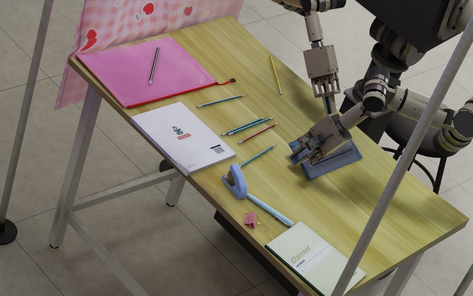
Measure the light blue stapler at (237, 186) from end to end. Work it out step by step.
Physical span ≈ 8.3 cm
Edge pixels: (229, 170), (243, 198)
Apparent span = √((243 − 229)² + (198 − 170)²) = 31 px
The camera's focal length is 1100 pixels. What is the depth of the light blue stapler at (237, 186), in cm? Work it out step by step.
Distance = focal length × physical span ÷ apparent span = 1100 × 8.3 ÷ 31 = 294.5 cm
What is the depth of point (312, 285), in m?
2.693
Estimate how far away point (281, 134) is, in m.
3.133
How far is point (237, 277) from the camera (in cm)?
371.6
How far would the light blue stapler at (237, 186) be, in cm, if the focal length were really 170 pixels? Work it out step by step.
Distance = focal length × physical span ÷ apparent span = 170 × 8.3 ÷ 31 = 45.5 cm
